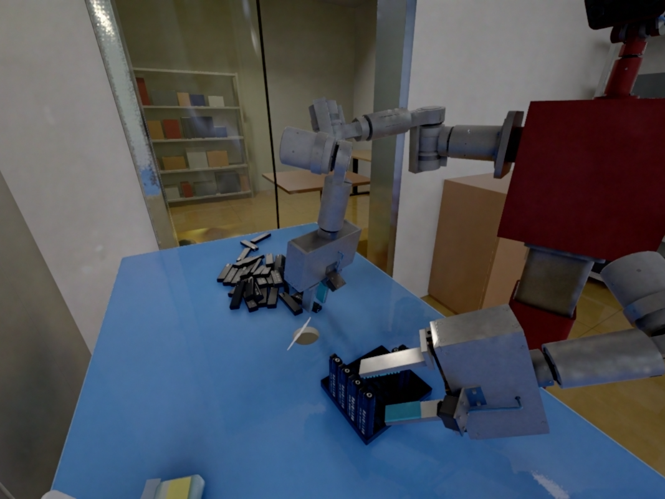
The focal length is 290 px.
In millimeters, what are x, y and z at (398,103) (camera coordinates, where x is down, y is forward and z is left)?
(-757, 1482, -348)

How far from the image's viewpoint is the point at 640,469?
318 mm

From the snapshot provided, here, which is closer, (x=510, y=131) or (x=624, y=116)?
(x=624, y=116)

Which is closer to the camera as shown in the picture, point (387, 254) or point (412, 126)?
point (412, 126)

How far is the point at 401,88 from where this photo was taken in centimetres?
145.1

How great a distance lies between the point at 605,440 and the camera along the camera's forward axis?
0.348 meters

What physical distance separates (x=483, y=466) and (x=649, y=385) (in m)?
1.900

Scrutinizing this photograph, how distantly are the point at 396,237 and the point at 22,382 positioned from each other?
167.0cm

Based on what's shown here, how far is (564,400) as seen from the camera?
1.373 meters

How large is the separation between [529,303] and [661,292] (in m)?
0.484

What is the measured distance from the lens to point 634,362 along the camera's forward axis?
248 mm

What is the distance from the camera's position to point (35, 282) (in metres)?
0.986

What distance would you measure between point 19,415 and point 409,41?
1.960m

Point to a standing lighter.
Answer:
[366, 398]

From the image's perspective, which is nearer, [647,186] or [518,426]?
[518,426]

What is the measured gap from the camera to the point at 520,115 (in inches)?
24.98

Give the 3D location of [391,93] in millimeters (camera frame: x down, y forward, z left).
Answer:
(-828, 1518, -316)

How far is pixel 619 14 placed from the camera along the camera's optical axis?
1.515 ft
